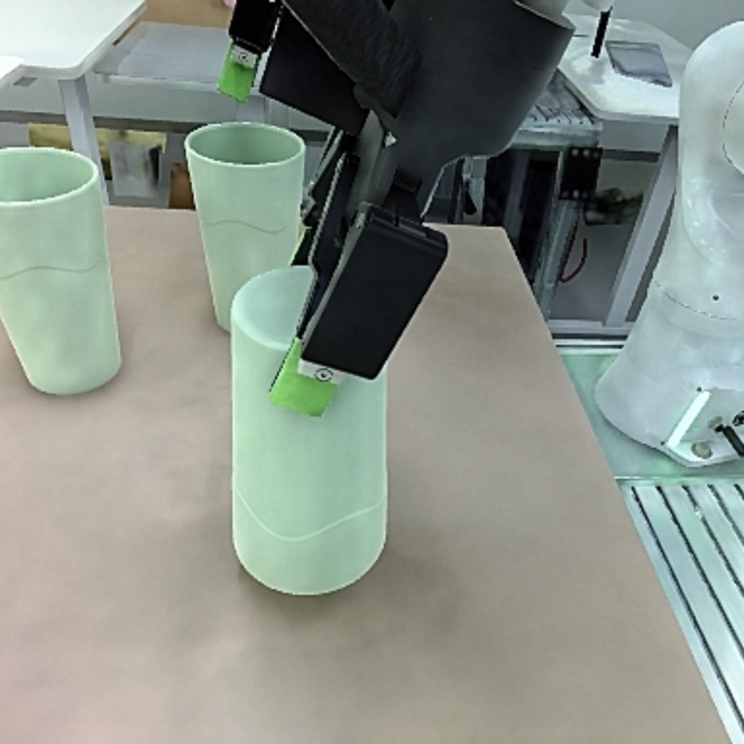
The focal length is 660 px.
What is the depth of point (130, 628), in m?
0.362
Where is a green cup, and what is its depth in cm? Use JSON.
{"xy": [2, 194], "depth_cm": 45.3}
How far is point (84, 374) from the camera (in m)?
0.488
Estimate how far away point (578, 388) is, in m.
0.784
